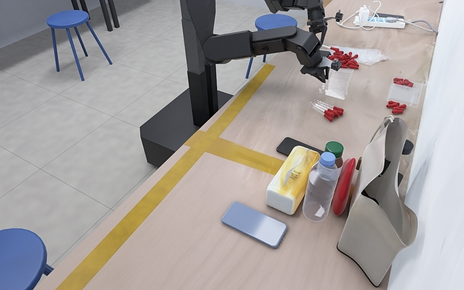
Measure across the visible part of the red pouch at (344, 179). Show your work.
Real span ~ 15.0 cm
Edges: (336, 215), (350, 158)
Span in the image = sqrt((350 - 336)**2 + (215 - 158)**2) = 59 px
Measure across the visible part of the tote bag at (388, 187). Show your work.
Real span ~ 35.6 cm
Edges: (367, 277), (405, 122)
Span in the image = sqrt((405 - 367)**2 + (277 - 122)**2) = 160 px
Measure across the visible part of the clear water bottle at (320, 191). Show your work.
Real span ~ 6.4 cm
Edges: (306, 188), (333, 194)
Span in the image = sqrt((333 - 306)**2 + (194 - 188)**2) = 28 px
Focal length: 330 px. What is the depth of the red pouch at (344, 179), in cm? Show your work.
Depth = focal length * real span / span in the image = 330 * 15.0 / 59 = 83.9 cm
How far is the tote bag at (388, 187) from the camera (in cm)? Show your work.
Depth = focal length * real span / span in the image = 330 * 35.6 / 160 = 73.4 cm
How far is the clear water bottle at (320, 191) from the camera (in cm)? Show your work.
Depth = focal length * real span / span in the image = 330 * 6.4 / 28 = 75.4 cm
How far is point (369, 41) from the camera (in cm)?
158.6
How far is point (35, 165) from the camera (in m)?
2.05
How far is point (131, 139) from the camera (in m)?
2.22
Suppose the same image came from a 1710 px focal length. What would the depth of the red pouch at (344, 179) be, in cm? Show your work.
Depth = focal length * real span / span in the image = 1710 * 15.0 / 59 = 434.7 cm
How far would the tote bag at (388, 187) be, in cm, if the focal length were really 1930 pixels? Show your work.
Depth = focal length * real span / span in the image = 1930 * 35.6 / 160 = 429.4 cm
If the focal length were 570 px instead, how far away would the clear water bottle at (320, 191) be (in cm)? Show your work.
Depth = focal length * real span / span in the image = 570 * 6.4 / 28 = 130.3 cm
